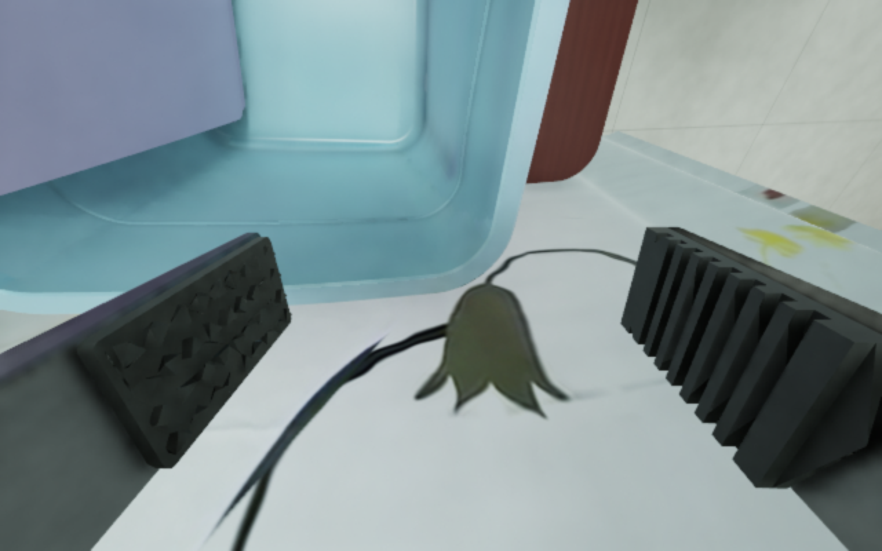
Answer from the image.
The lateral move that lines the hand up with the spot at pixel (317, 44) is 0.127 meters to the left.
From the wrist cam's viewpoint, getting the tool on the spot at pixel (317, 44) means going up.
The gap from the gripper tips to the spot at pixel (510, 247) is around 0.227 meters.
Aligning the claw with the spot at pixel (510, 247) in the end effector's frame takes 0.053 meters to the right and 0.071 meters down.
